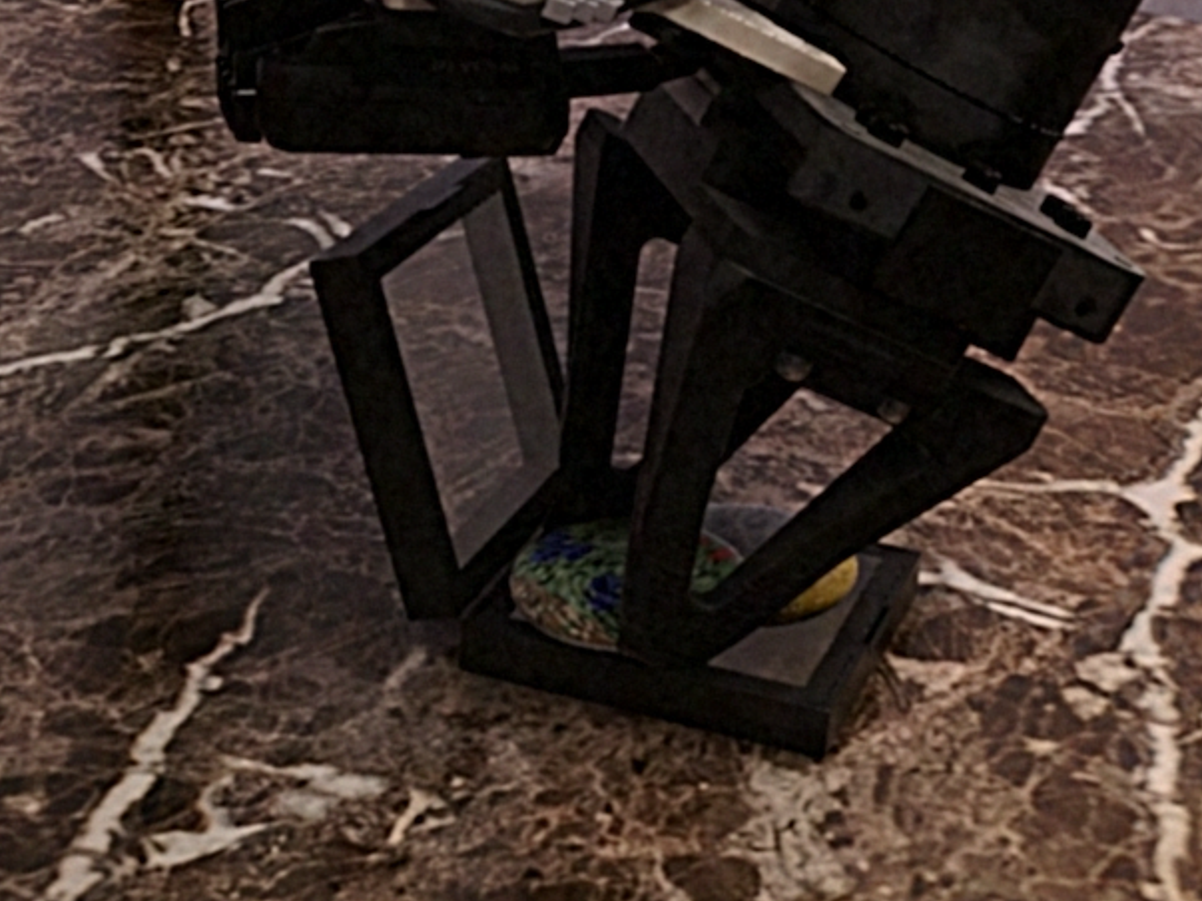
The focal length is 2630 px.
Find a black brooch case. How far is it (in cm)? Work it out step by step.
Pixel: (431, 497)
Opposite edges: (403, 195), (506, 563)
Span in pixels = √((506 − 403)² + (563 − 195)²) = 382 px
Physical span ≈ 7.1 cm
Distance from the camera = focal length × physical span / span in pixels = 2630 × 7.1 / 382 = 48.9 cm
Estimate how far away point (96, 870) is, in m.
0.410
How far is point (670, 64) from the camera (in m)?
0.438
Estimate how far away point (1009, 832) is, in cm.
44.1
